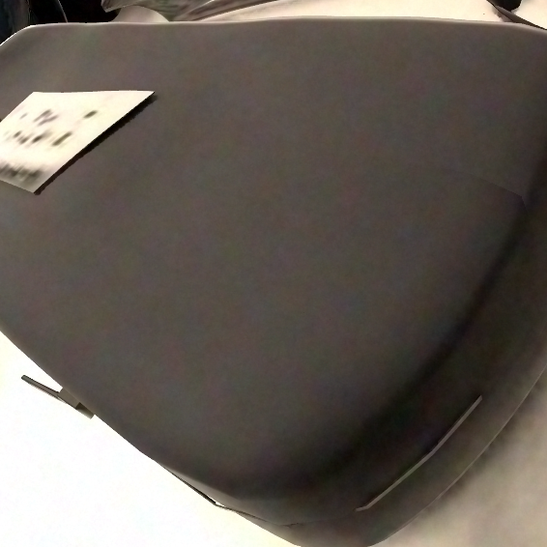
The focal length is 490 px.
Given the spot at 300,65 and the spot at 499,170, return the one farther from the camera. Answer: The spot at 300,65.
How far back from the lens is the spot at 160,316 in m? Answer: ~0.088 m.
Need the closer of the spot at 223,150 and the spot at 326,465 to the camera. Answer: The spot at 326,465.
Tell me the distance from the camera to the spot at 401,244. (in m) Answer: ~0.081 m.
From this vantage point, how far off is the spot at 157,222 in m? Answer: ~0.108 m.
